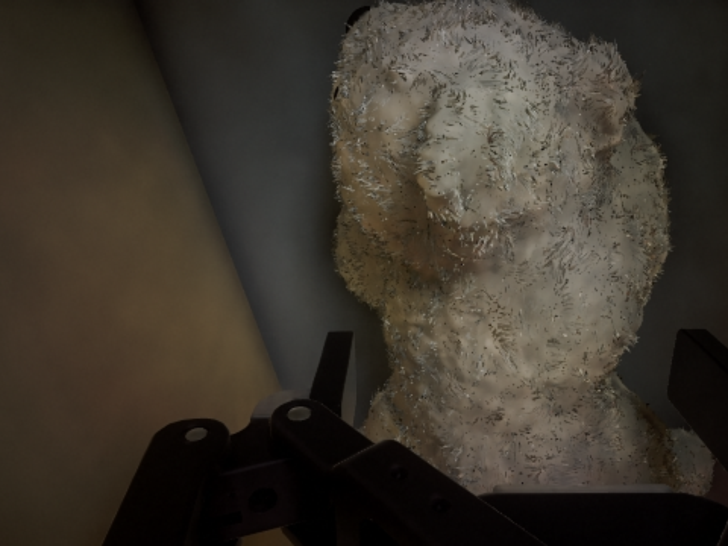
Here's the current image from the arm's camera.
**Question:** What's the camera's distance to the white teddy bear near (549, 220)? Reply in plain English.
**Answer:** I'd estimate 5 inches.

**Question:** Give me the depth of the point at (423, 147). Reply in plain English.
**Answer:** It's about 4 inches away.

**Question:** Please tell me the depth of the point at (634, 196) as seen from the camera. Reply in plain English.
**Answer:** Its depth is about 6 inches.

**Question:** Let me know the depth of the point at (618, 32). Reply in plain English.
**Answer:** About 7 inches from the camera.

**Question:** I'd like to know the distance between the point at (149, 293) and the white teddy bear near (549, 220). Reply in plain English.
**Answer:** Best guess: 4 inches.

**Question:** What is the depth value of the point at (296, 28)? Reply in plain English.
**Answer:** Estimated at 7 inches.

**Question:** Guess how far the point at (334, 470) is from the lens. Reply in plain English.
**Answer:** Roughly 4 inches from the viewpoint.

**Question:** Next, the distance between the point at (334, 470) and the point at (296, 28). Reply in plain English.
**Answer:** It's about 6 inches.

